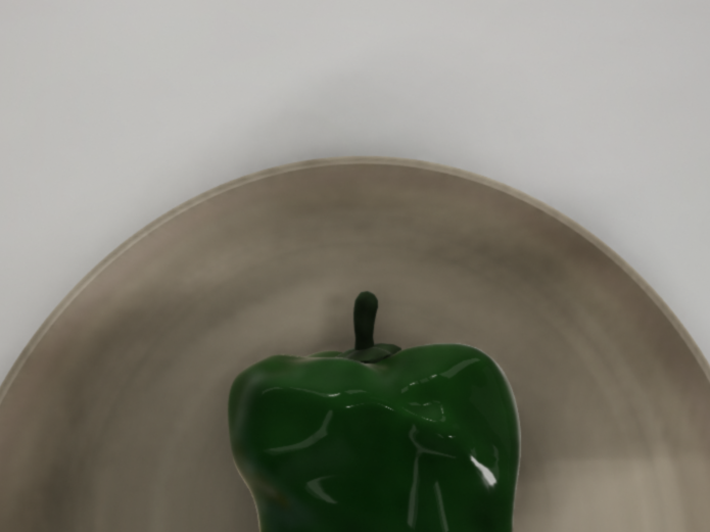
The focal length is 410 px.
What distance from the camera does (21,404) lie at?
126 millimetres

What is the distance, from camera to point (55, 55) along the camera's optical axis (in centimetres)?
17.8

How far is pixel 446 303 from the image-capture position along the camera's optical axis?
5.84 inches

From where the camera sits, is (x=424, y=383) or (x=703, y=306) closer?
(x=424, y=383)

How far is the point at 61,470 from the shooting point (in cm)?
13.5

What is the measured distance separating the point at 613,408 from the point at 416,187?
0.101 m

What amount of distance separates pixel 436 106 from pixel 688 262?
4.52 inches

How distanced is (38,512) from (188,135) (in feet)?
0.456

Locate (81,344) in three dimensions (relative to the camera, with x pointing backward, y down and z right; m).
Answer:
(-0.135, 0.025, -0.088)

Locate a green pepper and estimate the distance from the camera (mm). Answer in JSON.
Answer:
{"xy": [432, 477], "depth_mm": 79}

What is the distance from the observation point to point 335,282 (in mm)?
150

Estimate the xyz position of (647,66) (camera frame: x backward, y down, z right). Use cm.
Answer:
(-17.3, -8.5, 12.4)

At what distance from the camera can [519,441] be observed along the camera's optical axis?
0.081 meters

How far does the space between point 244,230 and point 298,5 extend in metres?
0.108

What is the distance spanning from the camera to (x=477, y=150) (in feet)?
0.546

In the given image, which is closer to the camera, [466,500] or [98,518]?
[466,500]

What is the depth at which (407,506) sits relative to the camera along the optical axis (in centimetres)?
8.1

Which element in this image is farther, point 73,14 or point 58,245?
point 73,14
